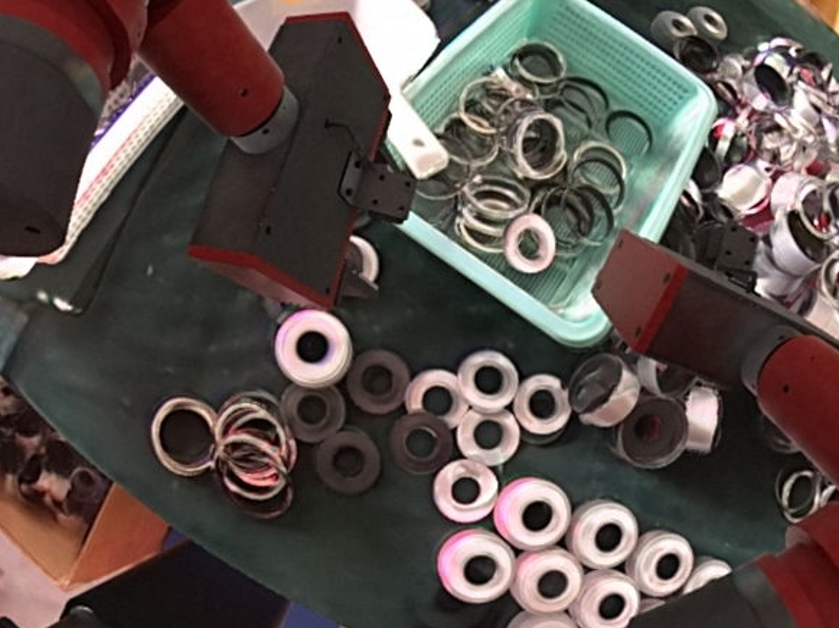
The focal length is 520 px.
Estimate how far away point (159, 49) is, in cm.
15.3
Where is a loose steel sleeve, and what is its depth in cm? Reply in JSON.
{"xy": [604, 372], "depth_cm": 49.6}
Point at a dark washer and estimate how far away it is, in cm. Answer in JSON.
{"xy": [443, 450], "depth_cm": 44.2}
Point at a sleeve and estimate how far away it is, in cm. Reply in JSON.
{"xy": [529, 563], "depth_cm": 40.5}
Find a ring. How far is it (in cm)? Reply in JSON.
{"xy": [479, 172], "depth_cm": 54.6}
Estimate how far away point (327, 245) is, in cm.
27.5
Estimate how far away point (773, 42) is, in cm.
70.1
